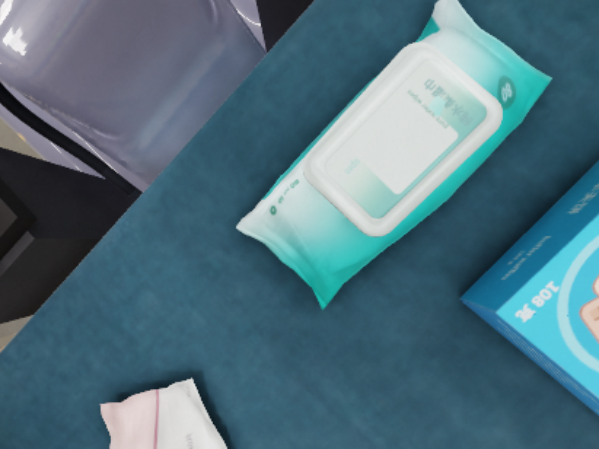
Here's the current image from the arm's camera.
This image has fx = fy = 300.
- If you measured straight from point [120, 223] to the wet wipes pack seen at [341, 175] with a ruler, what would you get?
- 18.9 cm
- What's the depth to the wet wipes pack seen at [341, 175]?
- 18.6 cm
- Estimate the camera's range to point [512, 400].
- 22.7 cm
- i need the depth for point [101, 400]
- 22.9 cm
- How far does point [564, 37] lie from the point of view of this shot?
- 24.6 cm
